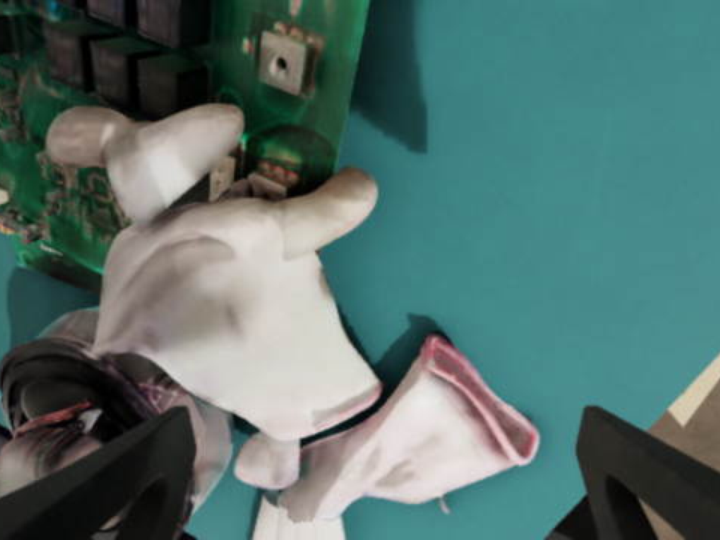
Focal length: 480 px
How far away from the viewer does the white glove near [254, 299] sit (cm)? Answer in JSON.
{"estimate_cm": 17.1}

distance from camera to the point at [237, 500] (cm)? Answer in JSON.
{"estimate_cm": 31.9}

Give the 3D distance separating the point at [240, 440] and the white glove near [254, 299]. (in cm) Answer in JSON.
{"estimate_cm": 15.5}

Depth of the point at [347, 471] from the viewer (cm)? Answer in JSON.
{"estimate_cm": 22.1}

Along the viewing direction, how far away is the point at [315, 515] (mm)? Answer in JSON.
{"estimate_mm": 242}

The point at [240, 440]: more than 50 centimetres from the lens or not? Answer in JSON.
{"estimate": false}

